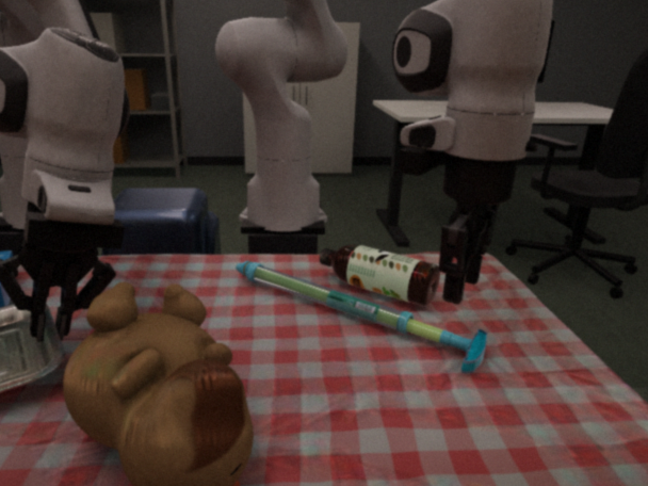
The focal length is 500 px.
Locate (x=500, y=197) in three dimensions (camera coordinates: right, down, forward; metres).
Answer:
(0.187, -0.048, 0.541)

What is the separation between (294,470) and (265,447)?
0.041 meters

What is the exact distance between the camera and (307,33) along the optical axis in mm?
902

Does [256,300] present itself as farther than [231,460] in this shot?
Yes

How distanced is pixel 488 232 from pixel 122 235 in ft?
1.362

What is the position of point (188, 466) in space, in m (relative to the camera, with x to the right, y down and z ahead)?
(-0.101, 0.166, 0.366)

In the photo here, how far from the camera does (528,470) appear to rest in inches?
18.56

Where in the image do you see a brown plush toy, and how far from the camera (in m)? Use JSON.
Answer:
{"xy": [164, 419], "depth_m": 0.374}

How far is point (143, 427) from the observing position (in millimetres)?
375

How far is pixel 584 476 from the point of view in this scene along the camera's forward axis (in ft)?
1.533

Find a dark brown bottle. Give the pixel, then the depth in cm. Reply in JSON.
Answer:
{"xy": [412, 275], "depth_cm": 72.9}

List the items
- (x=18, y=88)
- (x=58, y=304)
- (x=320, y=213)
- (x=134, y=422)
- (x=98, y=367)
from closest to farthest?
(x=134, y=422) → (x=98, y=367) → (x=18, y=88) → (x=58, y=304) → (x=320, y=213)

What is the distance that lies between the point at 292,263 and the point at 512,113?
481mm

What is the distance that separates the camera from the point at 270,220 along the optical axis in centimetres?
100.9

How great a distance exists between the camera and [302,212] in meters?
1.018

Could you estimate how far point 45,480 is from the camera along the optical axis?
0.436m

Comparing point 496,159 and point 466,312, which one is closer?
point 496,159

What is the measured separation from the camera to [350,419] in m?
0.525

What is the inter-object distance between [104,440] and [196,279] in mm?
410

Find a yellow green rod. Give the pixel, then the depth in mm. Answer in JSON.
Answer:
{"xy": [273, 278], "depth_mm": 773}
